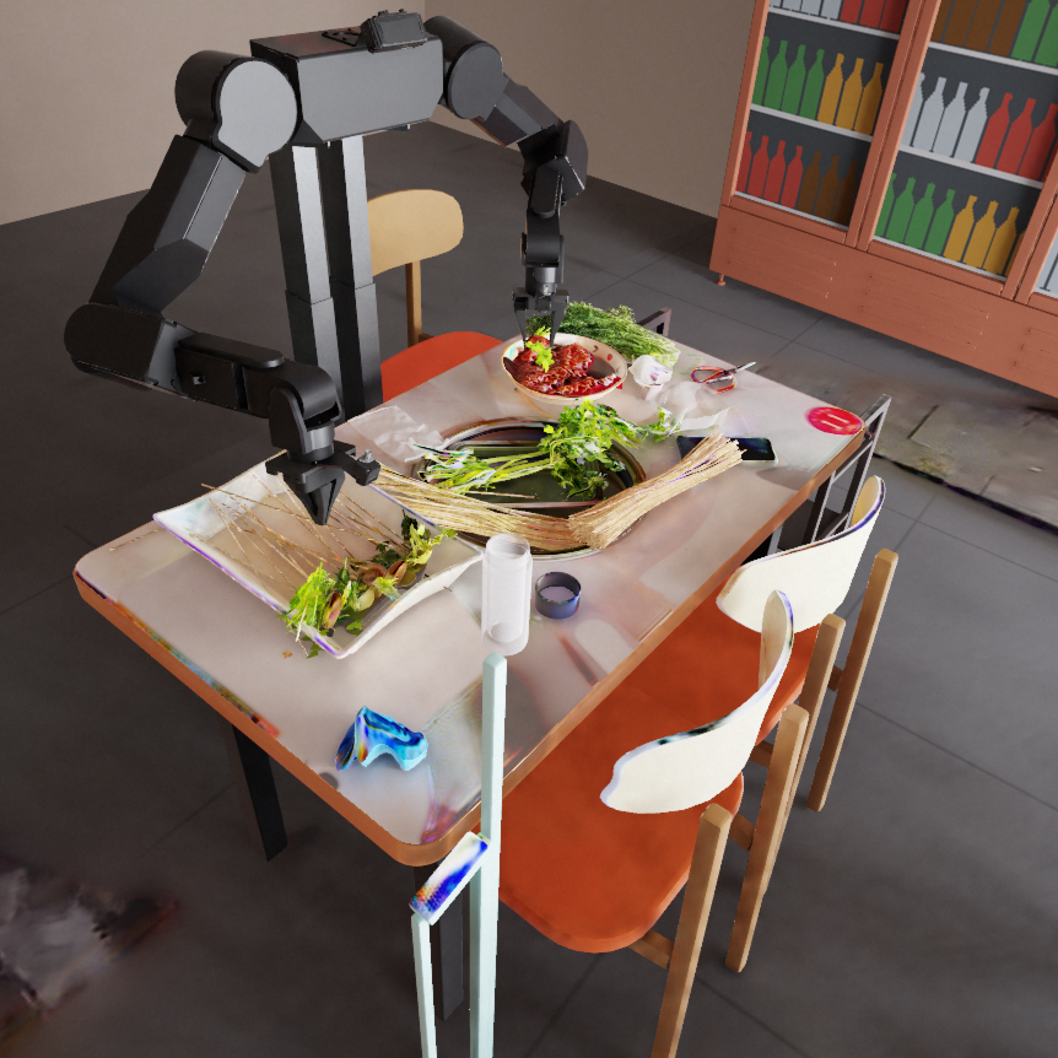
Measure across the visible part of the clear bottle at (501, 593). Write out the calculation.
True span: about 6.0 cm
Endpoints: (482, 593), (529, 594)
Apparent span = sqrt((529 - 482)^2 + (594 - 593)^2) = 47 px
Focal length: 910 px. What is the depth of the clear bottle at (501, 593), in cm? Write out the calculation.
Distance from the camera = focal length * true span / apparent span = 910 * 6.0 / 47 = 116.2 cm
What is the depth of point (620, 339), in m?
1.855
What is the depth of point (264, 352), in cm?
114.1
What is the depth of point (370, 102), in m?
1.338
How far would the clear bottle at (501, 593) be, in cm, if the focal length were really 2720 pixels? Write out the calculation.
Distance from the camera = focal length * true span / apparent span = 2720 * 6.0 / 47 = 347.2 cm
